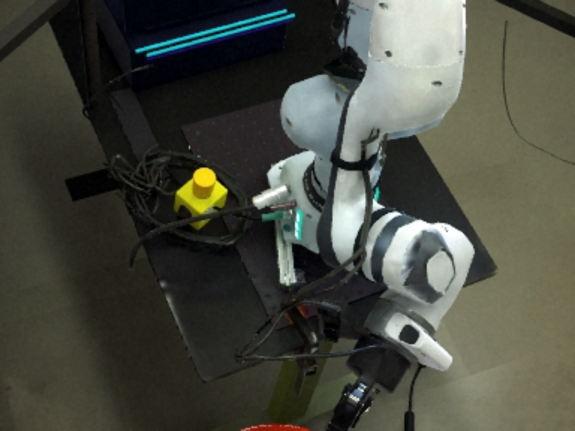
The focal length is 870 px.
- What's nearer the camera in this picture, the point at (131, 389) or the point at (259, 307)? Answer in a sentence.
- Between the point at (131, 389) and the point at (259, 307), the lens is nearest to the point at (259, 307).
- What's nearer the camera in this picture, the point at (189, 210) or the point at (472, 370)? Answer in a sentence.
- Between the point at (189, 210) and the point at (472, 370), the lens is nearest to the point at (189, 210).
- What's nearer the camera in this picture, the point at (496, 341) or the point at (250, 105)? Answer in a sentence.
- Between the point at (496, 341) and the point at (250, 105), the lens is nearest to the point at (250, 105).
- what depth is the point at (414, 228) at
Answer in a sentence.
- The camera is separated from the point at (414, 228) by 1.07 meters.
